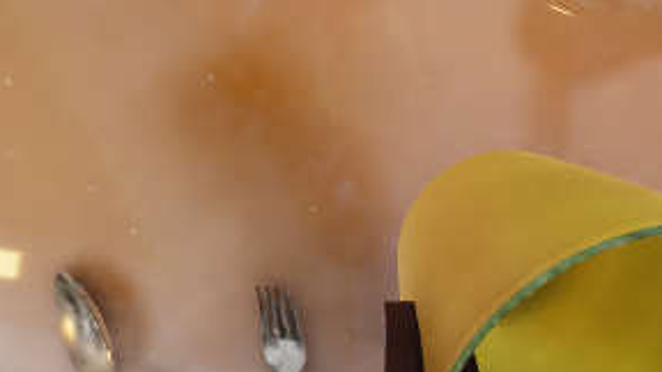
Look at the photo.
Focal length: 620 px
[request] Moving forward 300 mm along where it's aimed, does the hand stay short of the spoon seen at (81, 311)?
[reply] No
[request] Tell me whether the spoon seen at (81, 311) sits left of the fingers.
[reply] Yes
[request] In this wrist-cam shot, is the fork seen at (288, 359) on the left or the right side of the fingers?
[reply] Left
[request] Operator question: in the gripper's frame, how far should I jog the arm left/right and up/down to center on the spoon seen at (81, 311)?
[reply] Left: 14.9 cm, down: 7.2 cm
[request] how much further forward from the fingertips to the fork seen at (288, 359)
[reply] About 15.2 cm
